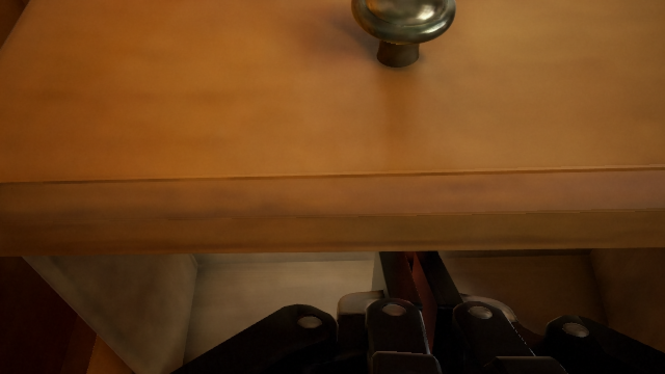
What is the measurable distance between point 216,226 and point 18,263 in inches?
9.86

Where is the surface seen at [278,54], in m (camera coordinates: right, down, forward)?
(-0.013, -0.031, 0.135)

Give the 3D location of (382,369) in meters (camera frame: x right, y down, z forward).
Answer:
(0.008, 0.030, 0.094)

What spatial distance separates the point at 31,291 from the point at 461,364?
0.939 feet

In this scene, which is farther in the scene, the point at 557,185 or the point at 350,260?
the point at 350,260

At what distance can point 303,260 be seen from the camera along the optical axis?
26.3 centimetres

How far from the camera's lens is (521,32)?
13.4 cm

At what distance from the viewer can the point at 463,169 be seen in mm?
110

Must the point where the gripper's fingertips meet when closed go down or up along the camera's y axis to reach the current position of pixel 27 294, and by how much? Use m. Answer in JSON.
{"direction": "down", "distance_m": 0.034}

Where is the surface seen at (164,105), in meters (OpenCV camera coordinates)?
(-0.037, -0.018, 0.127)

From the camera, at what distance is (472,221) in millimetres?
112

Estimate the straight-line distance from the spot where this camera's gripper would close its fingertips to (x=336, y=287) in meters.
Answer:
0.090

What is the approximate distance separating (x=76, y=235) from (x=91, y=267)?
0.050 m

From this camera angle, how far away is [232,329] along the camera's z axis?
0.809 feet

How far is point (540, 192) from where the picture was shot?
10.9 centimetres

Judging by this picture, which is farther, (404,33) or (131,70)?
(131,70)

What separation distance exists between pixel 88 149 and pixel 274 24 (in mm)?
54

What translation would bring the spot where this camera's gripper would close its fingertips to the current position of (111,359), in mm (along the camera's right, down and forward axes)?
(-102, 38, 43)

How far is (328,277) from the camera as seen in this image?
25.8 centimetres

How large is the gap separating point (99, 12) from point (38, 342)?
0.250 m

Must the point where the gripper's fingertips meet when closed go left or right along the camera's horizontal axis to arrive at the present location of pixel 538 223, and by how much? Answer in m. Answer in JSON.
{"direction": "right", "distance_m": 0.020}

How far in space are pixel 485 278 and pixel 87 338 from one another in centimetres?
25.9

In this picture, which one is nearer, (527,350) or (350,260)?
(527,350)

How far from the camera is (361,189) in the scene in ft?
0.366

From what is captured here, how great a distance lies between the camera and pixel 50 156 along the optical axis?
0.120 m

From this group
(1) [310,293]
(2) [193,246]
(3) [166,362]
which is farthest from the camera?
(1) [310,293]

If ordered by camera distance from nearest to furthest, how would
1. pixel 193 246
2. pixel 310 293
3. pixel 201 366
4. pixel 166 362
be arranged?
pixel 201 366 < pixel 193 246 < pixel 166 362 < pixel 310 293
